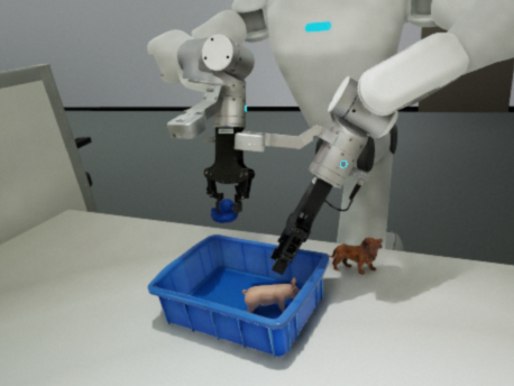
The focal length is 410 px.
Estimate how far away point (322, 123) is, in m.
1.06
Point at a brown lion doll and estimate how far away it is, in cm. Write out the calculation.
Location: (369, 247)
Endpoints: (354, 245), (361, 274)
Size in the image = sqrt((361 - 354)^2 + (274 - 245)^2) = 30 px
Real size: about 5.5 cm
Distance from the camera = focal length * real size / size in the image = 410 * 5.5 / 30 = 75.2 cm
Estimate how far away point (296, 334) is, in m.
0.60
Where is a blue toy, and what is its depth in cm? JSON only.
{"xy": [223, 212], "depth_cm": 73.6}
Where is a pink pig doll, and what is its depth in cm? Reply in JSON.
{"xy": [286, 293], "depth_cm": 63.7}
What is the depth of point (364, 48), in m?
0.90
